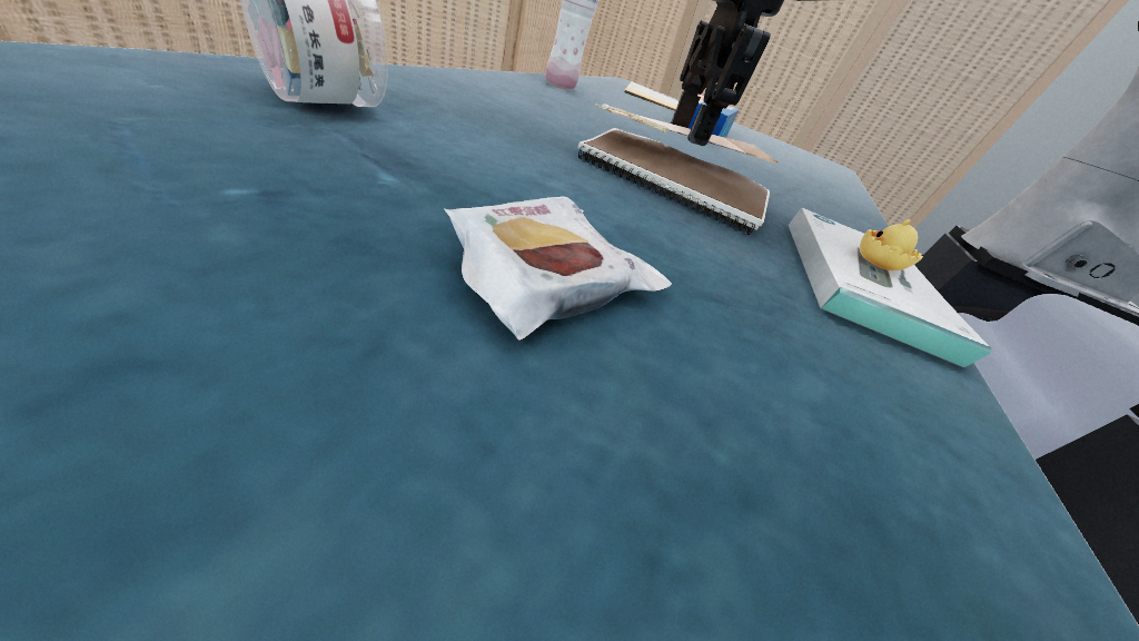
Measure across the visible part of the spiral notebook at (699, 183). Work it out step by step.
Actual size ≈ 20.3 cm
Opposite edges: (594, 136), (765, 213)
Apparent size = √((765 - 594)² + (213 - 136)²) = 188 px
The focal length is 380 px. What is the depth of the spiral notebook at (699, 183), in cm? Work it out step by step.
Depth = focal length · actual size / apparent size = 380 · 20.3 / 188 = 41.0 cm
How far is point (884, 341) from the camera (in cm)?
27.7
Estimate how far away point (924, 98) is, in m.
1.20
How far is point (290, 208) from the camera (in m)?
0.20
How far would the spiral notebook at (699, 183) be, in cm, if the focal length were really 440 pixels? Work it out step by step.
Depth = focal length · actual size / apparent size = 440 · 20.3 / 188 = 47.5 cm
